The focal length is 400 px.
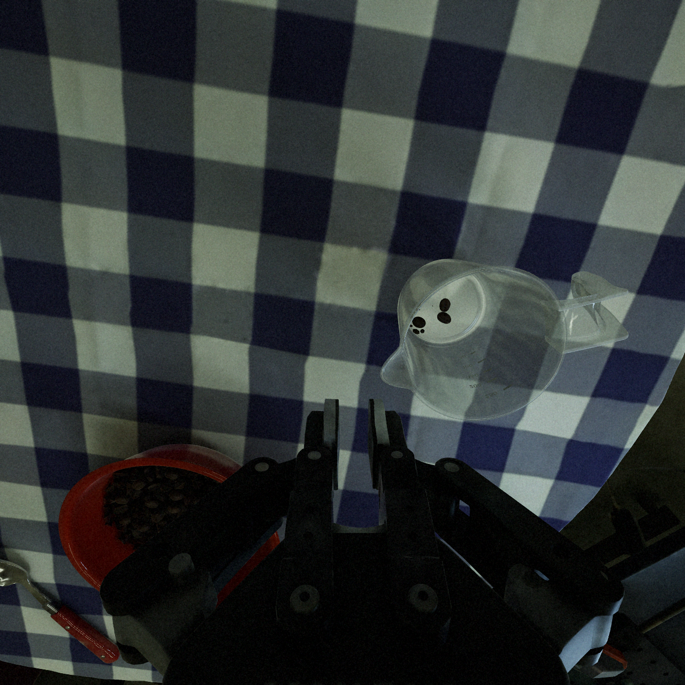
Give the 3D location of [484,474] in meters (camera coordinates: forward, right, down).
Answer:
(0.332, 0.119, 0.111)

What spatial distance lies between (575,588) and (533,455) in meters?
0.251

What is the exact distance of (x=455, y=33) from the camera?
8.70 inches

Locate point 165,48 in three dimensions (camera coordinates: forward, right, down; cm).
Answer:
(22.6, -10.1, -16.8)

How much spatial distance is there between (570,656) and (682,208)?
0.916ft

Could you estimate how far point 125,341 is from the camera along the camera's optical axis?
29.3 cm

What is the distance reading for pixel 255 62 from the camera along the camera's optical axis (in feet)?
0.748

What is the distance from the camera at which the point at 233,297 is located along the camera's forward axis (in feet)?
0.917

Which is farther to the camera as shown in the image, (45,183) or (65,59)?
(45,183)

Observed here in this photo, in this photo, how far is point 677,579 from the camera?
1.194 ft

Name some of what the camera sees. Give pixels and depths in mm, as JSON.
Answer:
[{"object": "spoon", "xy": [79, 628], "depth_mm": 399}, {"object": "clear jug", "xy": [526, 349], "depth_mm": 228}]

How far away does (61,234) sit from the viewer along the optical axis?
0.266 meters

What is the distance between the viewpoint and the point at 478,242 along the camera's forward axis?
26.2cm

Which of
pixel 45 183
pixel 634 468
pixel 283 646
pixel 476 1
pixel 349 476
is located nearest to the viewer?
pixel 283 646

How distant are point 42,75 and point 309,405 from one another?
26.8 cm

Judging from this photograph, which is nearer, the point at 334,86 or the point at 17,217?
the point at 334,86

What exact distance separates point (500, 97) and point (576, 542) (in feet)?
5.094

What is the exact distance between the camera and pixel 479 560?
12.3 cm
